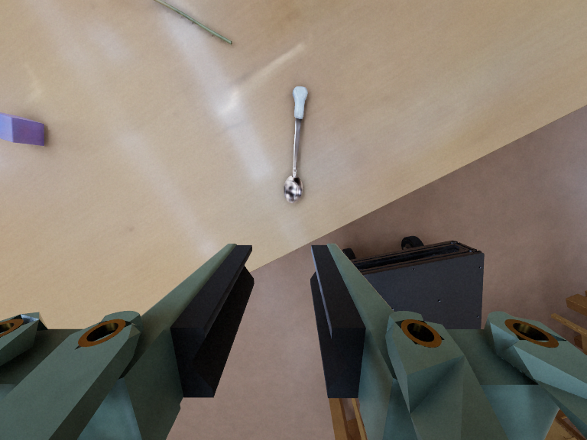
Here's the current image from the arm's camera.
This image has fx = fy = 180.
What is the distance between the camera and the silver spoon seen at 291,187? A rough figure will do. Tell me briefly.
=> Relative to the camera, the silver spoon seen at 291,187 sits at a depth of 26cm.
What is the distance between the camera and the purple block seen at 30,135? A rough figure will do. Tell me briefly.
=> Relative to the camera, the purple block seen at 30,135 sits at a depth of 23cm.
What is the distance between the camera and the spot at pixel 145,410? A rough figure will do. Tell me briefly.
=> Relative to the camera, the spot at pixel 145,410 sits at a depth of 3cm.
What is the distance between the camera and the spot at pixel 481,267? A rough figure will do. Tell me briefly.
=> Relative to the camera, the spot at pixel 481,267 sits at a depth of 70cm.
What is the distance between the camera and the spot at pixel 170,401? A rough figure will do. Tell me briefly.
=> Relative to the camera, the spot at pixel 170,401 sits at a depth of 4cm.
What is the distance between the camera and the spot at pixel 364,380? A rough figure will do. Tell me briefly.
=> Relative to the camera, the spot at pixel 364,380 sits at a depth of 4cm.
